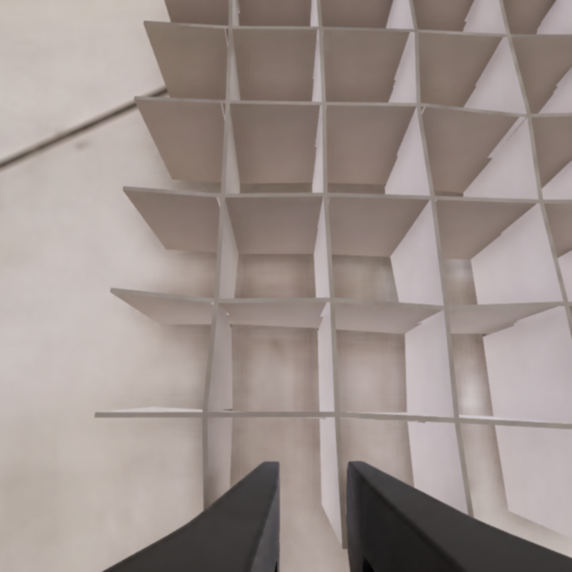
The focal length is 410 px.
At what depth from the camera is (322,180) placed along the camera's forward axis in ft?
0.256

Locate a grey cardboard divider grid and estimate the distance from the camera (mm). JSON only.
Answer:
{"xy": [300, 103], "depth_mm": 81}

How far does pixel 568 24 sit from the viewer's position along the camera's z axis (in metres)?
0.095

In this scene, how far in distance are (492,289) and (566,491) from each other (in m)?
0.041

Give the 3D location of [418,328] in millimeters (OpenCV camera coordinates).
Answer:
(28, 9, 85)

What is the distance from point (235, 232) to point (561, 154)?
7.6cm

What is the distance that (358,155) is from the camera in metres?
0.097

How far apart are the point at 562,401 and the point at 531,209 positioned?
0.035 m

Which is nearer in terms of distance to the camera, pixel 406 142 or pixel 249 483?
pixel 249 483

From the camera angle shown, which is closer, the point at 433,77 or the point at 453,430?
the point at 453,430

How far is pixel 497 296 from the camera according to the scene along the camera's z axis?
90mm

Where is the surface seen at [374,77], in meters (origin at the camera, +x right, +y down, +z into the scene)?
(0.021, -0.050, 0.099)

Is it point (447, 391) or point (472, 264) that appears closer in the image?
point (447, 391)

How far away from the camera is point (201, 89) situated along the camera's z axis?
0.104 m

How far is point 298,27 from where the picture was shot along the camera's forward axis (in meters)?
0.087

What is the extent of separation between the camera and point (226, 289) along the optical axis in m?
0.083

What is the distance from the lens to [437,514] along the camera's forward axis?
0.040m
